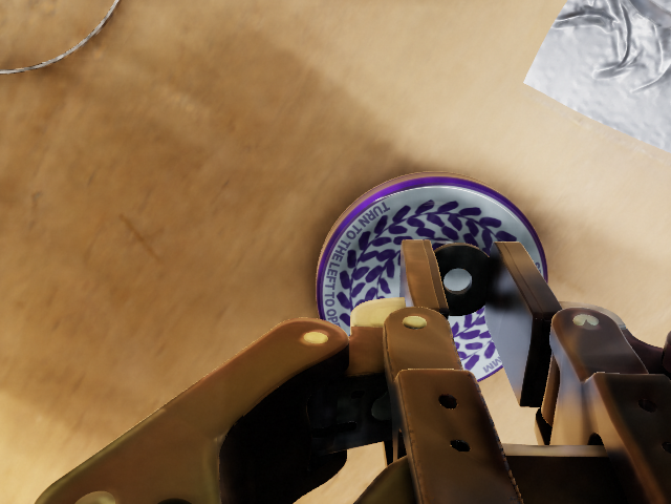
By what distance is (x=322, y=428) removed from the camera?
0.12 m

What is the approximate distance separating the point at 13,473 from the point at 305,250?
0.12 meters

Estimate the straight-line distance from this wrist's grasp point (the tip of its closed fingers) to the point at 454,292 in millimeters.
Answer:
4

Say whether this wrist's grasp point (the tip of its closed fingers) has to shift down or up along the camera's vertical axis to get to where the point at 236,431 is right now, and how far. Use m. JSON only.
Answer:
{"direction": "down", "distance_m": 0.019}

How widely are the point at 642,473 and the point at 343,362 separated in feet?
0.16

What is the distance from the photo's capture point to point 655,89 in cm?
18.5

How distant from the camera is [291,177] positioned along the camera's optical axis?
19.1 cm

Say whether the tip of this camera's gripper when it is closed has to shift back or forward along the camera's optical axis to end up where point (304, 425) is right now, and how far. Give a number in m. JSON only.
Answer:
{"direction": "back", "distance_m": 0.058}

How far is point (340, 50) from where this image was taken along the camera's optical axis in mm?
181

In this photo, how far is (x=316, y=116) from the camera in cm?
18.6

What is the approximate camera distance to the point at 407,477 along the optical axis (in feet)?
0.30

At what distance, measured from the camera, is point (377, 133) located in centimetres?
18.8

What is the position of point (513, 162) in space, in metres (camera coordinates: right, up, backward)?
(0.049, 0.025, -0.191)

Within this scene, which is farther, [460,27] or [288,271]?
[288,271]

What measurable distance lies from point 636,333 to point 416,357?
12.6cm

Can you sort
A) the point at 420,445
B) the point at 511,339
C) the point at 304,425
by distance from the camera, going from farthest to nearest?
1. the point at 511,339
2. the point at 304,425
3. the point at 420,445

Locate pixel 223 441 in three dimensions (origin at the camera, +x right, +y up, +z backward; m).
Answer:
(-0.015, -0.026, -0.094)

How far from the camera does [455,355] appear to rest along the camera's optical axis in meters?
0.11

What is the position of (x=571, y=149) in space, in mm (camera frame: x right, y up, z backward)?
(65, 28, -191)

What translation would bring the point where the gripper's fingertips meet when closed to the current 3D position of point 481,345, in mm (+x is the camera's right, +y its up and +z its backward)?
(12, -21, -31)

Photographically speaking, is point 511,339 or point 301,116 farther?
point 301,116

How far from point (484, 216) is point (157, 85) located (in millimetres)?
94

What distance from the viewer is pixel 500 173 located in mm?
192

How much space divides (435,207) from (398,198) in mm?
10

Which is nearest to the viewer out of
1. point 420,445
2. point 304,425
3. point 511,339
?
point 420,445

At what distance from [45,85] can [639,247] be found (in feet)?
0.56
